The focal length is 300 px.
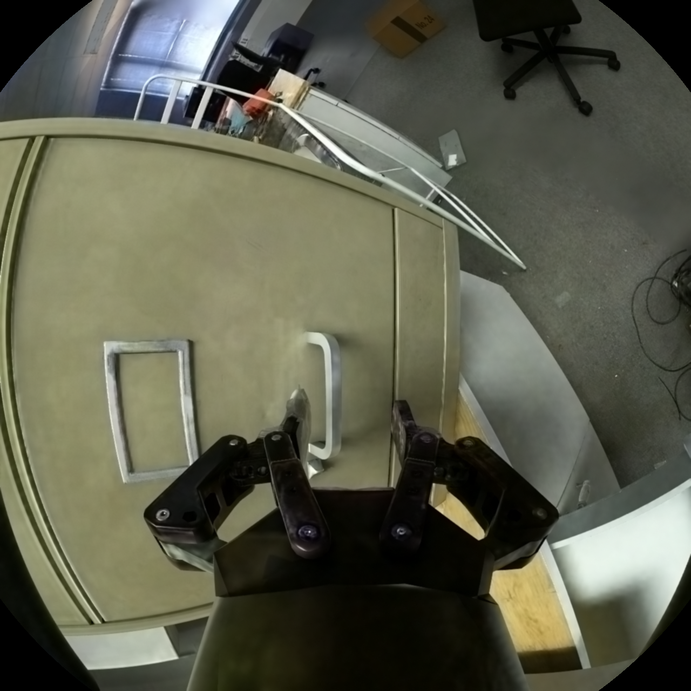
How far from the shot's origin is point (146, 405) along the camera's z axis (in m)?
0.146

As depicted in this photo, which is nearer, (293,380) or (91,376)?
(91,376)

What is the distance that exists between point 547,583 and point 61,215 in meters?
0.590

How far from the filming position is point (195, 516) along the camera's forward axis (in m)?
0.076

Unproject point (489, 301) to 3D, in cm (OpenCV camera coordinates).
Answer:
(41.2, -12.6, 77.2)

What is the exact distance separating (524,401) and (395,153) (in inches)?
42.95

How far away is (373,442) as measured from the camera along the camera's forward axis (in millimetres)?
269

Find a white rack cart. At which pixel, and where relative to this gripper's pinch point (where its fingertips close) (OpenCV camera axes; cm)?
(326, 150), offset (-4.6, -48.7, 40.4)

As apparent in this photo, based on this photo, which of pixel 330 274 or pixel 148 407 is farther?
pixel 330 274

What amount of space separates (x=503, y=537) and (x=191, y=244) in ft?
0.695

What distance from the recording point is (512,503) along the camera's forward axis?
78mm

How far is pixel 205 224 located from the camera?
0.539ft

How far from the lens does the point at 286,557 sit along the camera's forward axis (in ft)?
0.215

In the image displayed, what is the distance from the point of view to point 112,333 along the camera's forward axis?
0.132 m

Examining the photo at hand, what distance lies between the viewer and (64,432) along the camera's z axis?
111 millimetres

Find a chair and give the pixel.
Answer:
(517,76)

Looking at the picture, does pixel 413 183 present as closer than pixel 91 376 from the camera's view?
No

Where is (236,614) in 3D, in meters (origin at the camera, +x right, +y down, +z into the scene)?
(-0.020, 0.049, 0.036)

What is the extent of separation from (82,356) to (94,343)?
0.036 ft
